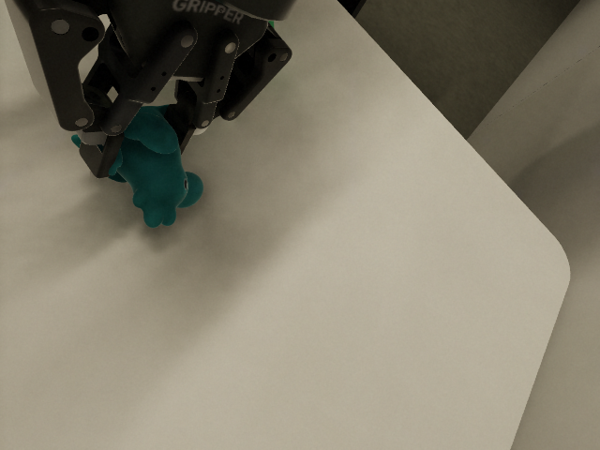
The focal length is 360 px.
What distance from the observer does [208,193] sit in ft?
0.913

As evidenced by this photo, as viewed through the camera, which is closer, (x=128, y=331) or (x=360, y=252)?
(x=128, y=331)

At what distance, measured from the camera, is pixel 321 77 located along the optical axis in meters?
0.370

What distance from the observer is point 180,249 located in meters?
0.255

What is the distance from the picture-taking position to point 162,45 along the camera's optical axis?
0.154 m

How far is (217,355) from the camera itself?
9.51 inches

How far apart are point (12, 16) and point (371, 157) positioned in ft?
0.942

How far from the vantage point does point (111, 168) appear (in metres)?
0.205

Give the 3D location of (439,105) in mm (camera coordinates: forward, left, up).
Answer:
(1675, -639, 549)

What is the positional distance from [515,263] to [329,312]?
233 mm

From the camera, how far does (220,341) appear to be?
245mm

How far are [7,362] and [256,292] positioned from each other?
0.481 ft

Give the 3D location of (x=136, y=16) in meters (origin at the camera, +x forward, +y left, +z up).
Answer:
(0.139, 0.063, 0.080)

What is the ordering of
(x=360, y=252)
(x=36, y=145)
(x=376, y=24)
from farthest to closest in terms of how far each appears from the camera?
(x=376, y=24), (x=360, y=252), (x=36, y=145)

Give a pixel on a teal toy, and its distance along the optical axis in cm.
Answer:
(152,173), 21.6 cm

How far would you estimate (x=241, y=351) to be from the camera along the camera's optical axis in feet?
0.815

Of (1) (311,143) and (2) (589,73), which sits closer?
(1) (311,143)

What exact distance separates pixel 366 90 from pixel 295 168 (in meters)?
0.140
